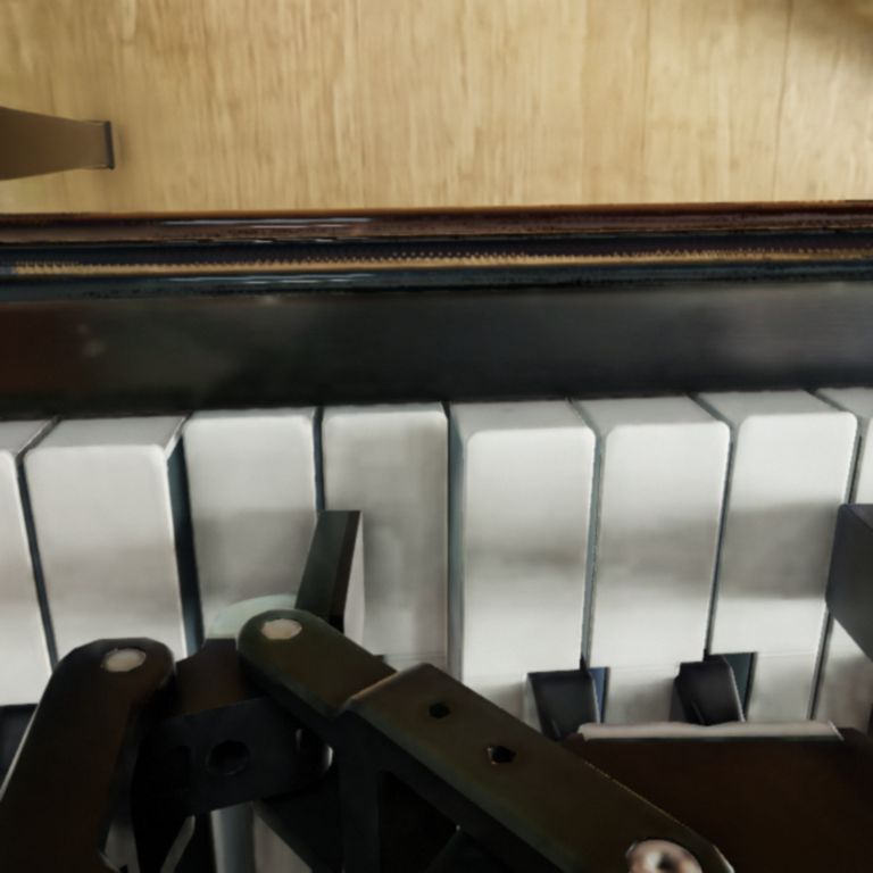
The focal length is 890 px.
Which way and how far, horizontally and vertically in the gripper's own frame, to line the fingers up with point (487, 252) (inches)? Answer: Shift 0.7 in left and 2.0 in up.
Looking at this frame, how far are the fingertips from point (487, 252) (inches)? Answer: It's 2.3 in.
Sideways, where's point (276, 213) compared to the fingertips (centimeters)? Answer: Estimate: 6.4 cm left.
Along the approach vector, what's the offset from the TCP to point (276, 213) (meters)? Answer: Point (276, 213) is 0.054 m ahead.
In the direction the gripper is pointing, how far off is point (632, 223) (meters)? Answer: Point (632, 223): 0.056 m.
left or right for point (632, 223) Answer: The answer is right.
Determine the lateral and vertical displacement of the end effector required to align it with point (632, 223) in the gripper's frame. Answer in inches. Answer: Go 0.8 in right and 2.1 in up.
